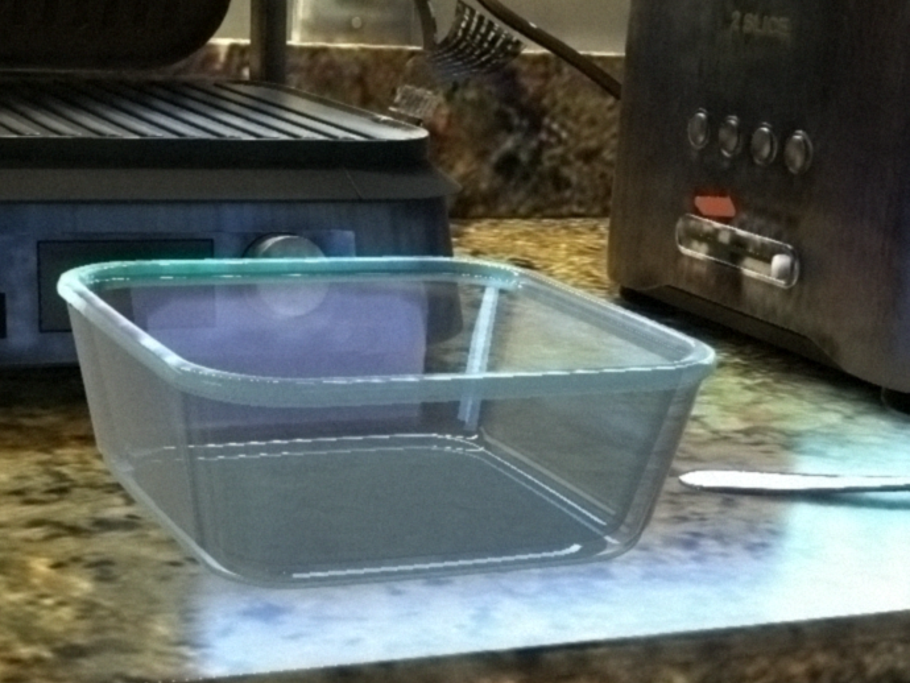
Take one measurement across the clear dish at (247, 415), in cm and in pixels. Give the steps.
True span ≈ 17.5 cm
Opposite edges: (92, 426), (689, 417)
Span in pixels = √((689 - 92)² + (426 - 417)²) = 597 px
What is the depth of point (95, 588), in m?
0.53
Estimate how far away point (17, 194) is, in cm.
68.1
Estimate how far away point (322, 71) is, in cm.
111.3
